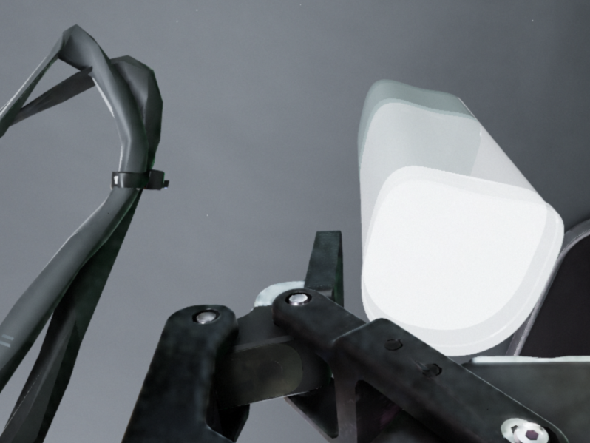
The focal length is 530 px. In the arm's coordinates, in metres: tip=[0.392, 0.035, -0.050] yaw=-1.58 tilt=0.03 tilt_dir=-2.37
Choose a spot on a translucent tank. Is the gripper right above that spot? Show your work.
Translucent tank: pixel (398, 127)
Spot straight below the gripper: (458, 200)
Gap right in the image ≈ -0.016 m
Gap up in the image ≈ 0.007 m
Image right, in the arm's axes = (cos(yaw), sin(yaw)) = (cos(-1.58), sin(-1.58)) = (-0.009, -1.000)
Image up, in the arm's axes = (-sin(yaw), cos(yaw)) = (1.000, -0.009)
Move = gap right · image right + gap up · image up = -0.016 · (-0.009, -1.000) + 0.007 · (1.000, -0.009) = (0.007, 0.016) m
New position = tip + move = (0.392, 0.035) + (0.007, 0.016) = (0.399, 0.051) m
Length of the move = √(0.007² + 0.016²) = 0.017 m
Lined up (within 0.02 m)? 0.017 < 0.02, so yes
